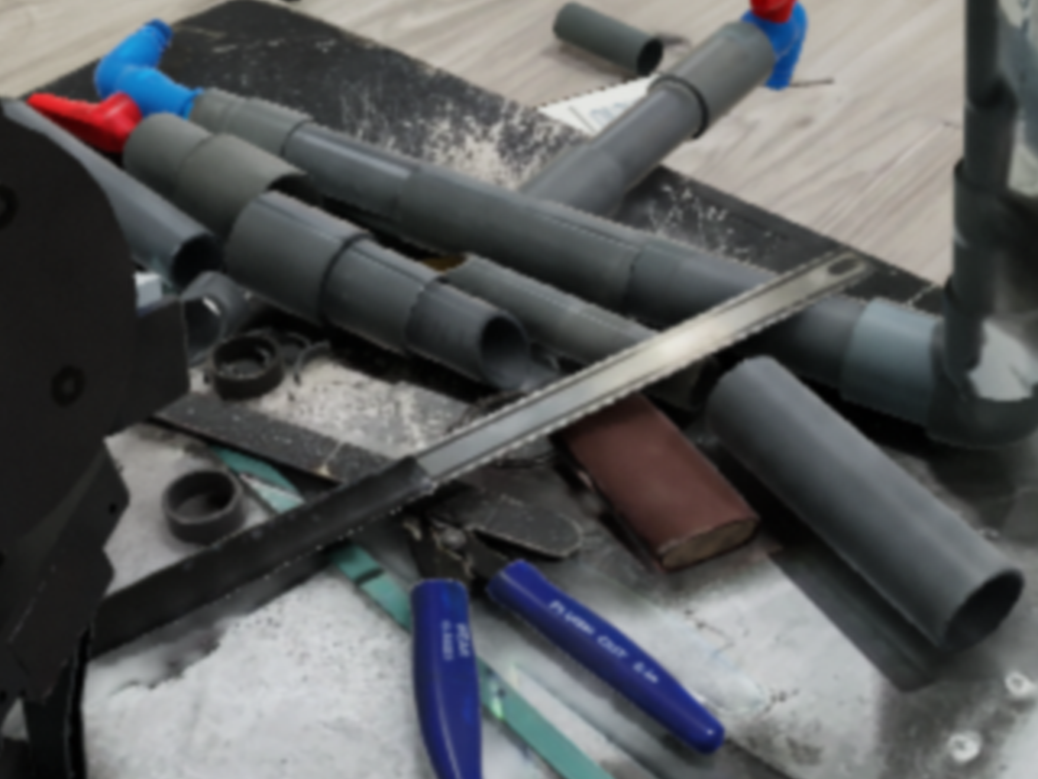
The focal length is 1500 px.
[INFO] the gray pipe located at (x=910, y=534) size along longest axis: 12.2 centimetres
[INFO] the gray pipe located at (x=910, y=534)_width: 3.3 centimetres
